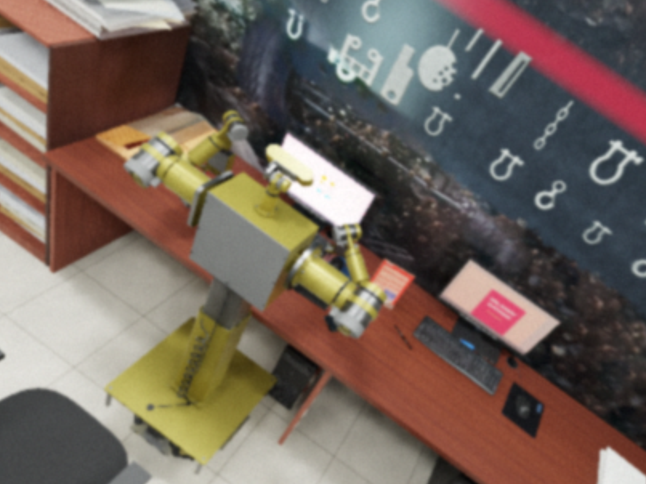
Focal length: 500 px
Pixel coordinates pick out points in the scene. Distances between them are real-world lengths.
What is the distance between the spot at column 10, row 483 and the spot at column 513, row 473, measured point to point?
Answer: 1.7m
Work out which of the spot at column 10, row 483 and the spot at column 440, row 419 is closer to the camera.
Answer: The spot at column 10, row 483
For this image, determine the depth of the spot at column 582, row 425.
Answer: 2.1m
